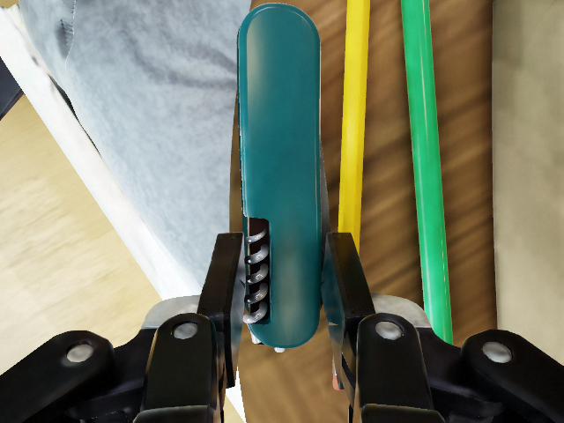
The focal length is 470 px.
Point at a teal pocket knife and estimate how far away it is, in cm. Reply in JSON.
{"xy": [287, 142], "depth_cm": 12.1}
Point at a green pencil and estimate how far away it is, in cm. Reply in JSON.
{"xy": [419, 118], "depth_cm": 15.0}
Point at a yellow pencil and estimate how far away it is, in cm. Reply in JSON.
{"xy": [350, 92], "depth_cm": 14.8}
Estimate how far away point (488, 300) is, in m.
0.17
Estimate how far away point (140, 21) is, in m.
0.60
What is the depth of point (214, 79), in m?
0.62
